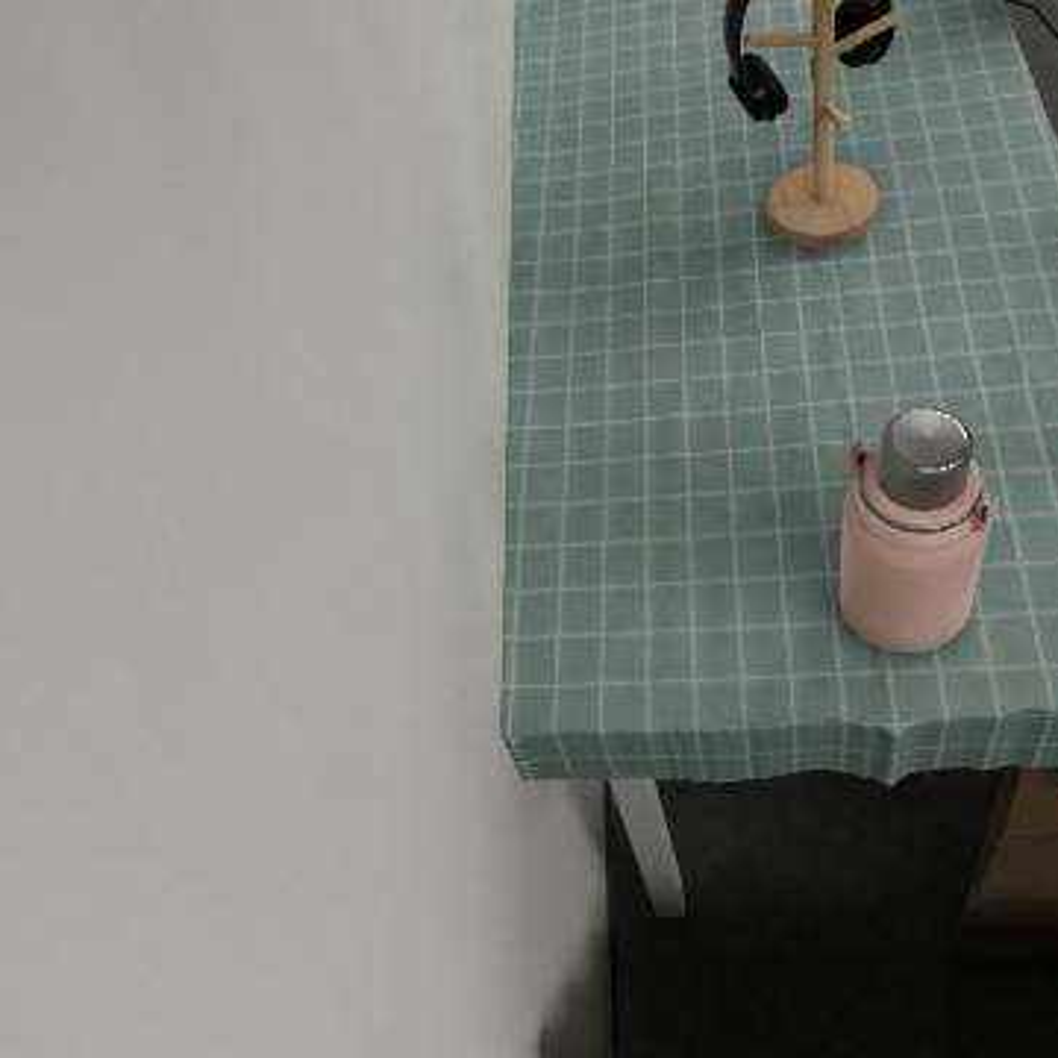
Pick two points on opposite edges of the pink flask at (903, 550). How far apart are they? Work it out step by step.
True size ≈ 10.5 cm
Edges: (844, 538), (981, 566)
Size in pixels = √((981 - 844)² + (566 - 538)²) = 140 px
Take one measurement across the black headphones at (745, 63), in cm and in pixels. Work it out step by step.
True size ≈ 11.4 cm
Edges: (725, 14), (771, 123)
Size in pixels = √((771 - 725)² + (123 - 14)²) = 118 px
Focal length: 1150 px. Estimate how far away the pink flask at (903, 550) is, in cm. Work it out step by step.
Depth = focal length · true size / size in pixels = 1150 · 10.5 / 140 = 86.2 cm
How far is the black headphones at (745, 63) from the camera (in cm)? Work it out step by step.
Depth = focal length · true size / size in pixels = 1150 · 11.4 / 118 = 111.1 cm
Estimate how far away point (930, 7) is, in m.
1.411
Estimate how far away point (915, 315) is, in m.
1.141
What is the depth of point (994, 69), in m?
1.325
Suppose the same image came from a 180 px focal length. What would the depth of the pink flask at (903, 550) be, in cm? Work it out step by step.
Depth = focal length · true size / size in pixels = 180 · 10.5 / 140 = 13.5 cm
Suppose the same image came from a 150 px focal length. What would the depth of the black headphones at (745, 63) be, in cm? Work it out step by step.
Depth = focal length · true size / size in pixels = 150 · 11.4 / 118 = 14.5 cm
